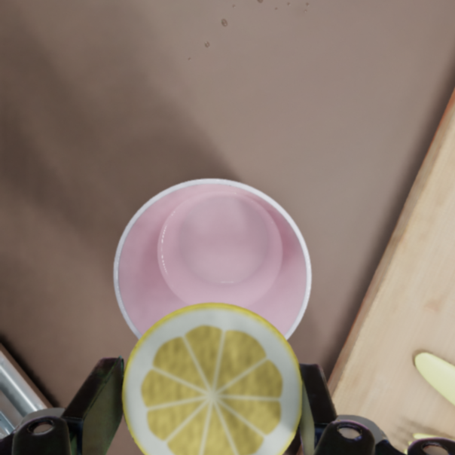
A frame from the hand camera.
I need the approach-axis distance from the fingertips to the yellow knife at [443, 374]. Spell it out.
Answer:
Eighty-five millimetres
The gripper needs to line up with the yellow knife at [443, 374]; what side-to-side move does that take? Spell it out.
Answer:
One hundred sixteen millimetres to the right
